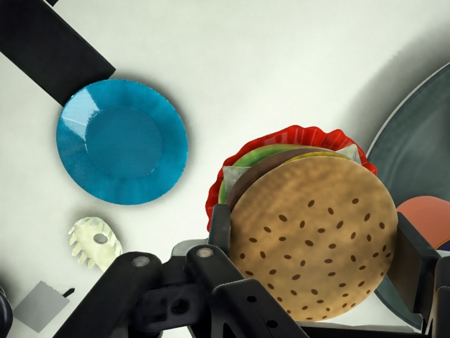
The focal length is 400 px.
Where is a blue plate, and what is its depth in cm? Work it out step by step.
Position in the image: (116, 144)
Endpoints: (56, 142), (188, 142)
Span in pixels = 188 - 56 = 132 px
Real span ~ 10.0 cm
Distance = focal length * real span / span in pixels = 400 * 10.0 / 132 = 30.3 cm
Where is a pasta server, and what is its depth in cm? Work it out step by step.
Position in the image: (88, 249)
Endpoints: (77, 259), (109, 227)
Span in pixels = sqrt((109 - 77)**2 + (259 - 227)**2) = 45 px
Real span ~ 3.7 cm
Distance = focal length * real span / span in pixels = 400 * 3.7 / 45 = 32.9 cm
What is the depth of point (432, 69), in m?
0.288
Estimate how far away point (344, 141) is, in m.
0.176
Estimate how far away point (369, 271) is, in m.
0.142
